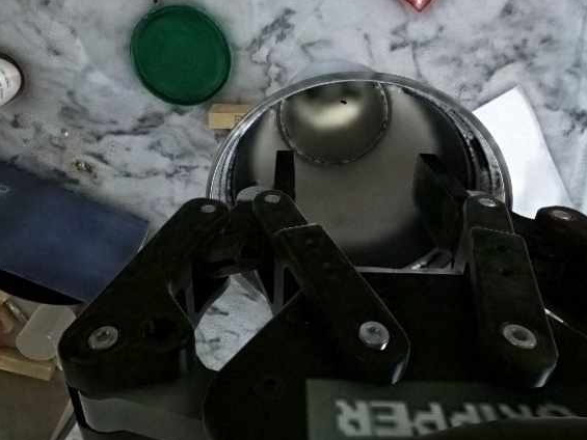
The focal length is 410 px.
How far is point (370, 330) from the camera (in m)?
0.073
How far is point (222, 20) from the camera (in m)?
0.347
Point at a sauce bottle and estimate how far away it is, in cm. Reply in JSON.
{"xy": [2, 79], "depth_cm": 33.9}
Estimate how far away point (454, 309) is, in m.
0.087
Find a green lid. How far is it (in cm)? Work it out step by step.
Location: (181, 45)
Endpoints: (181, 3), (181, 106)
Size in the image = 106 - 3 = 103 px
True size ~ 8.9 cm
Distance = focal length * true size / size in the image = 410 * 8.9 / 103 = 35.4 cm
